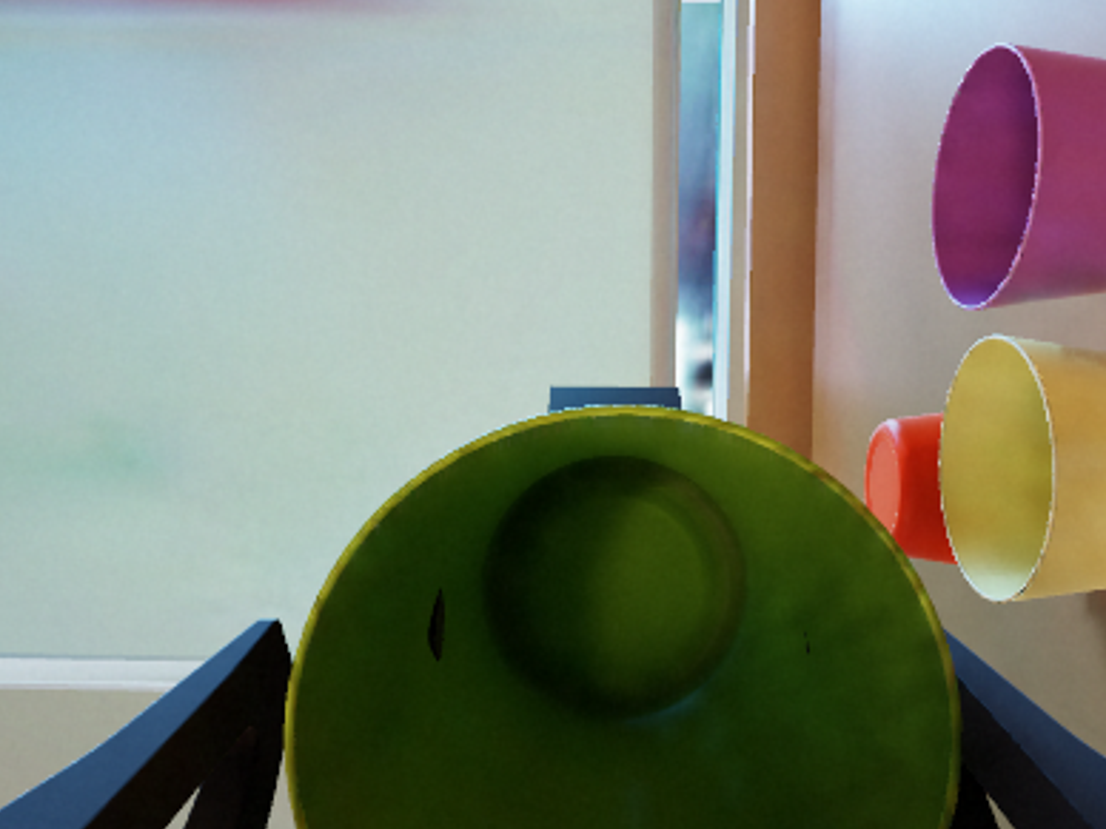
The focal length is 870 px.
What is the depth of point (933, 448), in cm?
33.4
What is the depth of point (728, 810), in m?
0.143
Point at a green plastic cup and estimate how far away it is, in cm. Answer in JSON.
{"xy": [771, 801], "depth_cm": 13.8}
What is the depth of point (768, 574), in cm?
16.7
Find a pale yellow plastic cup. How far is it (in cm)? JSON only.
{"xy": [1090, 508], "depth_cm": 22.1}
